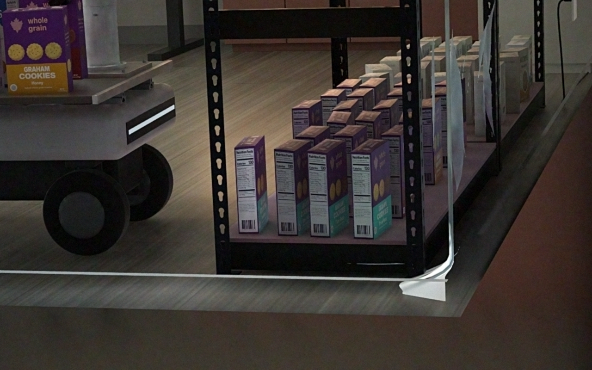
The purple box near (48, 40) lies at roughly 12 feet from the camera.
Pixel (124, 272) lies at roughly 12 feet from the camera.
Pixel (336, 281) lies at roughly 12 feet from the camera.
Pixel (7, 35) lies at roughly 12 feet from the camera.
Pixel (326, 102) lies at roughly 15 feet from the camera.
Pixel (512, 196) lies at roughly 15 feet from the camera.
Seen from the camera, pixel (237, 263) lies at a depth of 12 feet.
